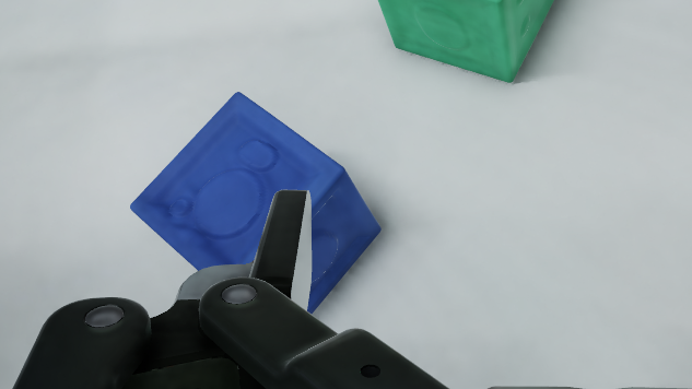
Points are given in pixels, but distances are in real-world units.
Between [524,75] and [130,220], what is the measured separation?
17.2 cm

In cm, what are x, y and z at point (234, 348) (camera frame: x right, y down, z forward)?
(-1.5, 2.1, 10.5)

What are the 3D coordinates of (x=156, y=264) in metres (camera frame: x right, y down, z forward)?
(-0.075, 0.028, 0.307)

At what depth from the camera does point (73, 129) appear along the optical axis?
348mm

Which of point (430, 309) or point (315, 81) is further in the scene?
point (315, 81)

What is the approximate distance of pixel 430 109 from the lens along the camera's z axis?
0.30 metres

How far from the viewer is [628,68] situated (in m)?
0.29

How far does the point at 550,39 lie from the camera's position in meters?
0.30

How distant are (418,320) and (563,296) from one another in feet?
0.17

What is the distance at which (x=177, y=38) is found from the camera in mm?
354

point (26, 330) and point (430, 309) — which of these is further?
point (26, 330)

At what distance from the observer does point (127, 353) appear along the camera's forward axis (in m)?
0.10

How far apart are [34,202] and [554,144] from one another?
0.22 meters

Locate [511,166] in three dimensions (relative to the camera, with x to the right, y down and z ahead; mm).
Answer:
(62, -11, 283)

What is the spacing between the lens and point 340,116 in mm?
312

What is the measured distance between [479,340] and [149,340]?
171 mm

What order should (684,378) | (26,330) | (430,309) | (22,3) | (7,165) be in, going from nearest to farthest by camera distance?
(684,378) → (430,309) → (26,330) → (7,165) → (22,3)

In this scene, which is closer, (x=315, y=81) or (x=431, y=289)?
(x=431, y=289)

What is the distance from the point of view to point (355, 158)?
302mm

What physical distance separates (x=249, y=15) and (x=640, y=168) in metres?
0.19

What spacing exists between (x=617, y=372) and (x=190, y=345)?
6.93 inches

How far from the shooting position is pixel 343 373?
0.09 m

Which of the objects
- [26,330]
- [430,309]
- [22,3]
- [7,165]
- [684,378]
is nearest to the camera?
[684,378]
